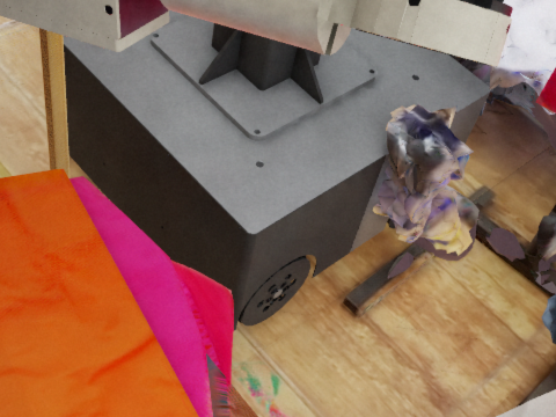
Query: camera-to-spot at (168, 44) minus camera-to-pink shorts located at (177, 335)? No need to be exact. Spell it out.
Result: fifty-eight centimetres
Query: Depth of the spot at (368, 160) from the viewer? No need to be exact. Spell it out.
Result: one hundred nineteen centimetres
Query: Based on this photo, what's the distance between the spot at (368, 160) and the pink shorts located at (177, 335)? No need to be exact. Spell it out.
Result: fifty-seven centimetres
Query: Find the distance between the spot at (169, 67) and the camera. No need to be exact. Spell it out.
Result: one hundred twenty-four centimetres
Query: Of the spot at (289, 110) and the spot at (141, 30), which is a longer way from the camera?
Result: the spot at (289, 110)
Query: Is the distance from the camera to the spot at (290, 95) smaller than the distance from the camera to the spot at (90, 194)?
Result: no
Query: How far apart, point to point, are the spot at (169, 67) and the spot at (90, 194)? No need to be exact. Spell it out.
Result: fifty-two centimetres
